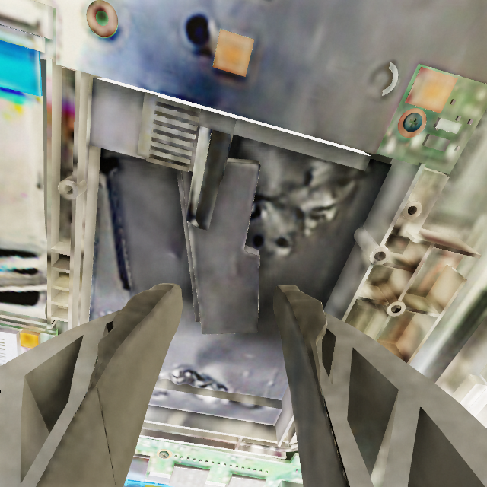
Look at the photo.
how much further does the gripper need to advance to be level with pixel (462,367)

1.0 centimetres

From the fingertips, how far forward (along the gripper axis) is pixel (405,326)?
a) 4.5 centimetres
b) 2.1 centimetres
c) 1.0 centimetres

c) 1.0 centimetres

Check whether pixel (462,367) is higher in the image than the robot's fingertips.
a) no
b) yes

a) no

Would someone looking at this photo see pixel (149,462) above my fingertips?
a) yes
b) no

b) no

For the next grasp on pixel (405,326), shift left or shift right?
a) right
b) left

a) right

